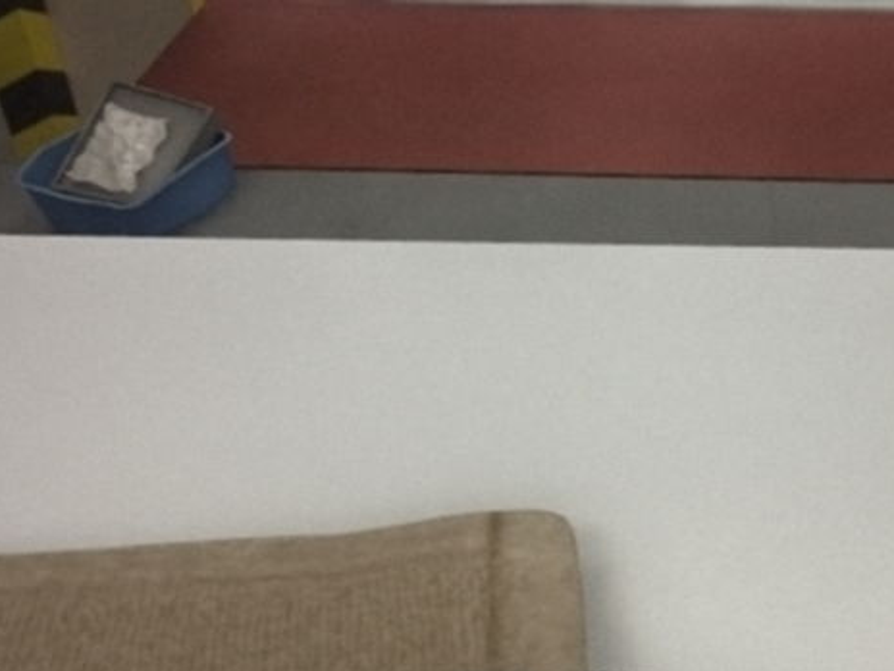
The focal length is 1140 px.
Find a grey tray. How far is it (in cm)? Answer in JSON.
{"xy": [197, 134], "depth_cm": 188.7}
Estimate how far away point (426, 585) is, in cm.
22.7
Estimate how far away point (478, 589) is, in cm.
22.5
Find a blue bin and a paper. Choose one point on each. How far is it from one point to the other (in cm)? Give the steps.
Blue bin: pixel (60, 213), depth ≈ 181.4 cm
Paper: pixel (139, 135), depth ≈ 187.9 cm
Gap across the image ≈ 16.9 cm
Depth gap = 187.9 − 181.4 = 6.5 cm
Distance = √(gap across the image² + depth gap²) = √(16.9² + 6.5²) = 18.1 cm
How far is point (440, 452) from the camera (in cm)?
27.0
